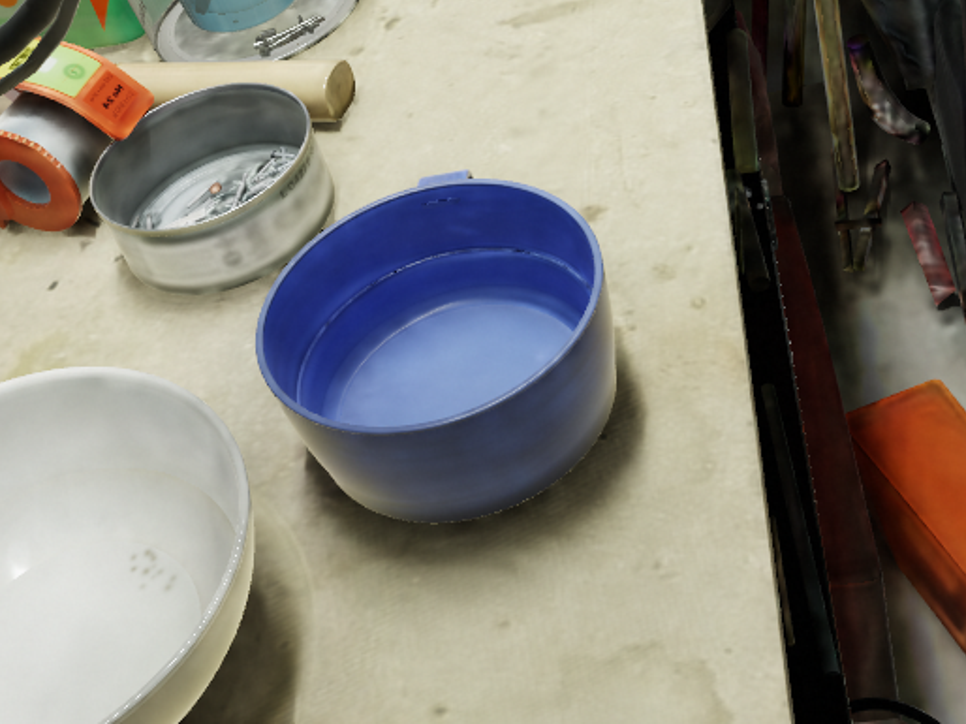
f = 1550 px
Roughly how far is the orange case seen at (938, 497) from the blue bowl seen at (461, 284) in the actual scene?
Options: 102.6 cm | 61.3 cm
102.6 cm
Does the blue bowl seen at (461, 284) fit in 6 cm of space side to side?
Options: Yes | No
No
Checking: how far is the orange case seen at (938, 497) from my camera right now?
Options: 144.2 cm | 241.7 cm | 86.1 cm | 405.1 cm
144.2 cm
